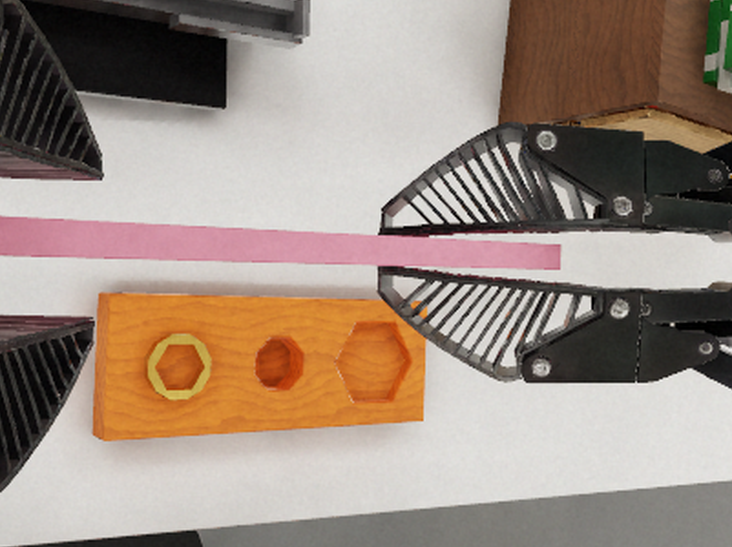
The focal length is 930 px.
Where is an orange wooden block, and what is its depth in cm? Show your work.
Location: (240, 358)
Opposite edges: (258, 431), (261, 297)
Span in the image = √((261 − 258)² + (431 − 297)²) = 134 px
True span ≈ 6.6 cm
Distance from the camera = focal length × true span ÷ span in the image = 930 × 6.6 ÷ 134 = 45.8 cm
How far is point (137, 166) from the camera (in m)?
0.44
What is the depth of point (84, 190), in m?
0.43
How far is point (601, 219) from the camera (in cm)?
24.7
